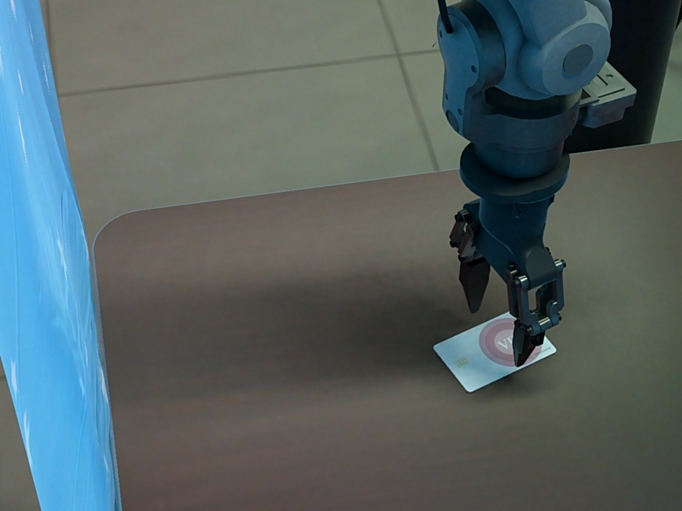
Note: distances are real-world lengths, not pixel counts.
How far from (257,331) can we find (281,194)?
16.0 centimetres

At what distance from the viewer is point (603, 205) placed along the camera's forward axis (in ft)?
4.26

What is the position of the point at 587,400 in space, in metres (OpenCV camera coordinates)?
(0.194, 0.114, 1.153)

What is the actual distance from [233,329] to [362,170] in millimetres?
1215

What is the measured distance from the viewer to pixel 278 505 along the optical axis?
3.560 feet

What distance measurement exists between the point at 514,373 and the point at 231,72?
1.48 metres

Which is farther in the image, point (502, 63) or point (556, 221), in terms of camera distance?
point (556, 221)

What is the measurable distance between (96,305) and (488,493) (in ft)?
3.94

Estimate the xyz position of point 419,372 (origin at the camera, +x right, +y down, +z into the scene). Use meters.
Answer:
(0.062, 0.093, 1.171)

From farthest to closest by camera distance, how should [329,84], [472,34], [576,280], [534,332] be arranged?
[329,84] → [576,280] → [534,332] → [472,34]

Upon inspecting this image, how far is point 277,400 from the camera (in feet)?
3.77

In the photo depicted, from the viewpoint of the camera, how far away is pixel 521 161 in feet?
3.27

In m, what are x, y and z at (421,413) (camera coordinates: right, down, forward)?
(0.062, 0.123, 1.143)

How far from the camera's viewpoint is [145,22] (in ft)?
8.69

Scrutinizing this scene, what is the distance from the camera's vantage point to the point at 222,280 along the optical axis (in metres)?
1.24

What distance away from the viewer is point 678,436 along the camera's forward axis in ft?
3.71

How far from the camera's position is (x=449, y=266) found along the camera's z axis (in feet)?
4.09

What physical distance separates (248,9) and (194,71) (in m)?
0.19

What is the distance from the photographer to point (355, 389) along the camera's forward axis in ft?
3.80

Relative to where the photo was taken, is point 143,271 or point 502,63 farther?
point 143,271

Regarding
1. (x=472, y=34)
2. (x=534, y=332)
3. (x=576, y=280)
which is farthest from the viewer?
(x=576, y=280)

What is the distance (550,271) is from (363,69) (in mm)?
1543

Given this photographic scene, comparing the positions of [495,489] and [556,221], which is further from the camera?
[556,221]
